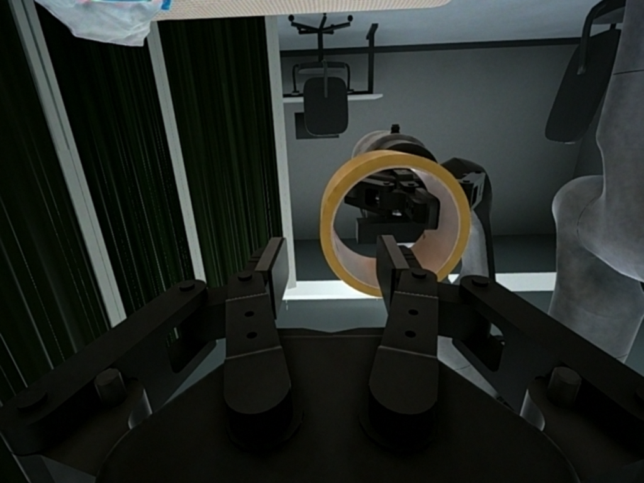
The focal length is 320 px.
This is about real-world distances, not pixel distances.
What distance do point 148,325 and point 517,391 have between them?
10.2 cm

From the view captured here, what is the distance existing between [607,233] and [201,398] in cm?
51.8

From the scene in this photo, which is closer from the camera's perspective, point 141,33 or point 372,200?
point 372,200

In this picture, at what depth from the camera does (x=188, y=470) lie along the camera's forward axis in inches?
2.12

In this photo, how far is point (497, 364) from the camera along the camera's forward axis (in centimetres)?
9.8

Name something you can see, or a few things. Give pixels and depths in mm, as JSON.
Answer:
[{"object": "yellow tape roll", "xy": [443, 240], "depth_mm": 205}]

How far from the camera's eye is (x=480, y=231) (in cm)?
46.7

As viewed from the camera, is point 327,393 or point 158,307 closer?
point 327,393

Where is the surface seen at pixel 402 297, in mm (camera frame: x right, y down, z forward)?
(22, 16, 89)

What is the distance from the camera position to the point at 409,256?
0.137 m

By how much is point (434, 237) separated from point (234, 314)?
0.168 m

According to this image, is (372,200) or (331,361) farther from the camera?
(372,200)

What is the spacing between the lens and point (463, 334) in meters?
0.107

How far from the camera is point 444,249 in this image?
19.8cm

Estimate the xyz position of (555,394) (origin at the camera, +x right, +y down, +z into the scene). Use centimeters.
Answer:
(5.0, 3.3, 7.0)

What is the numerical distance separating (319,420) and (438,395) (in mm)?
25

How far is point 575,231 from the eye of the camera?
48.2 cm

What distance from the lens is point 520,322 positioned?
85 millimetres
